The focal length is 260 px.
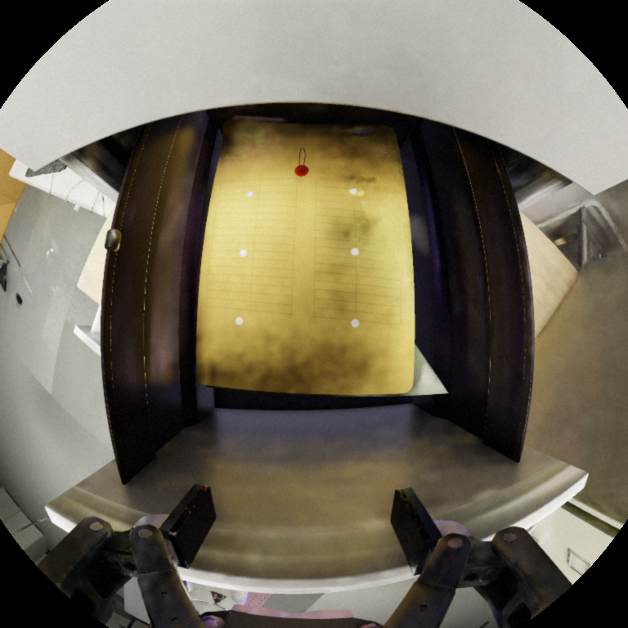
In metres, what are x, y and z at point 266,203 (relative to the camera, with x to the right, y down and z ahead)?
(-0.054, -0.128, 0.277)

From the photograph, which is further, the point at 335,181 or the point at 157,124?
the point at 335,181

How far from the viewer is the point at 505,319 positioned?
0.182 meters

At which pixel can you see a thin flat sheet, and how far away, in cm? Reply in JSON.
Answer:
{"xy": [422, 381], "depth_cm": 25.7}

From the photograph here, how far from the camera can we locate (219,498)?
0.136 meters

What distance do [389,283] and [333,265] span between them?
0.063 meters

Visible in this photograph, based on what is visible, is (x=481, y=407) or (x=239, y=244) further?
(x=239, y=244)

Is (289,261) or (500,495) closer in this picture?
(500,495)

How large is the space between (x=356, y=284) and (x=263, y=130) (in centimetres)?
25.2

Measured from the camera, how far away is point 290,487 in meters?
0.158

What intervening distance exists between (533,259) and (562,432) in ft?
1.428

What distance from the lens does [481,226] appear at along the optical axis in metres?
0.208

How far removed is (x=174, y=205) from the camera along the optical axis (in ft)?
0.773

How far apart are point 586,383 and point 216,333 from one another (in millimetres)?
554

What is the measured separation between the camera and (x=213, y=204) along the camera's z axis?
0.285m

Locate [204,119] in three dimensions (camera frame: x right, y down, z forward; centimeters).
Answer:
(-15.4, -27.4, 26.9)

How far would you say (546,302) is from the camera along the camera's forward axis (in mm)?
462

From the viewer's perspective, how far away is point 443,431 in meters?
0.242
